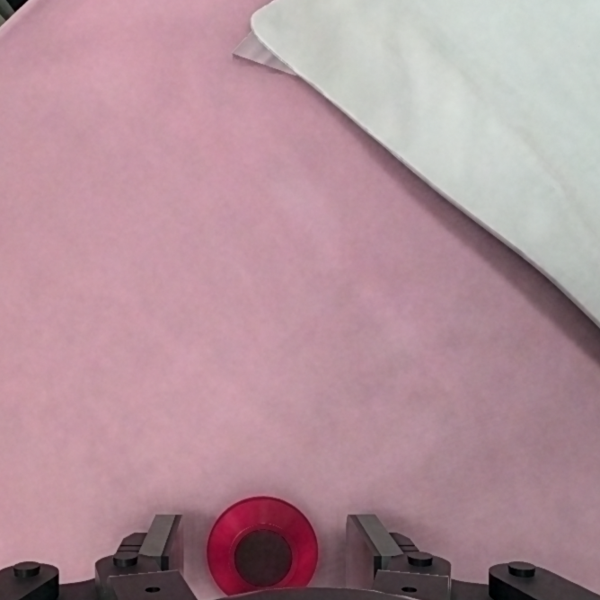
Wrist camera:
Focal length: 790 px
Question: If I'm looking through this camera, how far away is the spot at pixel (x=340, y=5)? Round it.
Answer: 20 cm

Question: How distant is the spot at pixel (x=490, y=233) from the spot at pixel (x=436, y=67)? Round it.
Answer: 4 cm

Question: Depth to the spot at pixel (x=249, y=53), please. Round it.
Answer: 20 cm

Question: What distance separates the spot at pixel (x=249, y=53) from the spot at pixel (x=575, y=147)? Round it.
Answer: 9 cm

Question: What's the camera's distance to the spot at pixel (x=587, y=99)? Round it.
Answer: 21 cm

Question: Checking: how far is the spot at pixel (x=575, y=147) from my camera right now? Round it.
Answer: 21 cm

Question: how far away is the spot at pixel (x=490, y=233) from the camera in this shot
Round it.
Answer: 21 cm

